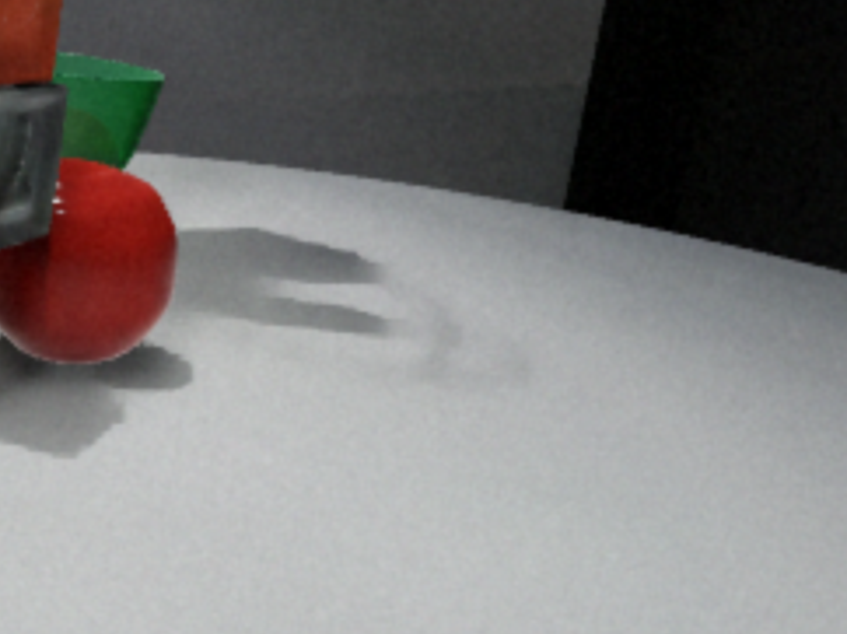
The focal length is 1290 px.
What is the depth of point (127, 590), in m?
0.321
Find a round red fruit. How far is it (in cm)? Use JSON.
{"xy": [120, 260], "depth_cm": 46.1}
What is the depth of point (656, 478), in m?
0.465
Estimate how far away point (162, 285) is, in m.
0.480
